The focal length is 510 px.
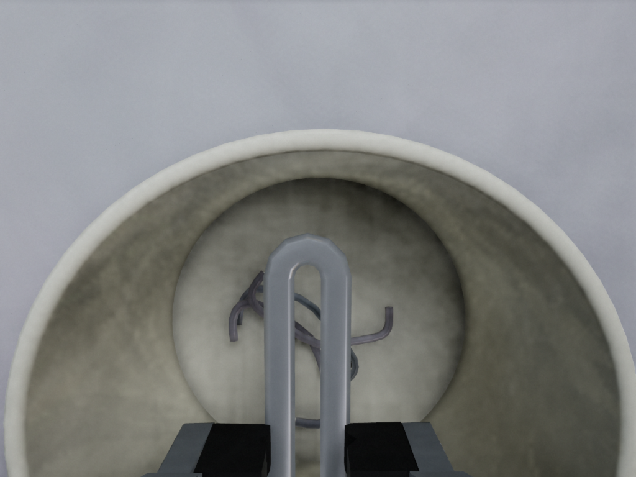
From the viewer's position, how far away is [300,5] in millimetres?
133

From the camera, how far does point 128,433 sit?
10.7 centimetres

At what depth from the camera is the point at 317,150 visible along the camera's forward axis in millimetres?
70

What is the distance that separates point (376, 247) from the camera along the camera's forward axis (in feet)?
0.445

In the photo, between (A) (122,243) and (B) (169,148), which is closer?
(A) (122,243)

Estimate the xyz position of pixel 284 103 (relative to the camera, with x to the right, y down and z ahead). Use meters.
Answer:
(-0.009, -0.036, 0.137)

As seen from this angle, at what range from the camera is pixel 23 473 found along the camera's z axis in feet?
0.250

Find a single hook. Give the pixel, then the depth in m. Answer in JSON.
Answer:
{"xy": [233, 328], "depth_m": 0.133}

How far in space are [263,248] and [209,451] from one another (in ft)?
0.220

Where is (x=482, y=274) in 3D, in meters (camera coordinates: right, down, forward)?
(0.038, 0.008, 0.117)

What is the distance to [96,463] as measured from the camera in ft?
0.309

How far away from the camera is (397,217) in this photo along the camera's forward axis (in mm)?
135

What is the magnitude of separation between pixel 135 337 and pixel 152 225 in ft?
0.129

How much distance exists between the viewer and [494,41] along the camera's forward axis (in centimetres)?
13.5

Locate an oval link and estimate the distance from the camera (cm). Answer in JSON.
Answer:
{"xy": [279, 353], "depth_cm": 8.2}

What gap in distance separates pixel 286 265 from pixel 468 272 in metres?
0.063

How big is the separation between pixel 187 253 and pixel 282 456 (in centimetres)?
6.5

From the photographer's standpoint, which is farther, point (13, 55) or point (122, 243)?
point (13, 55)
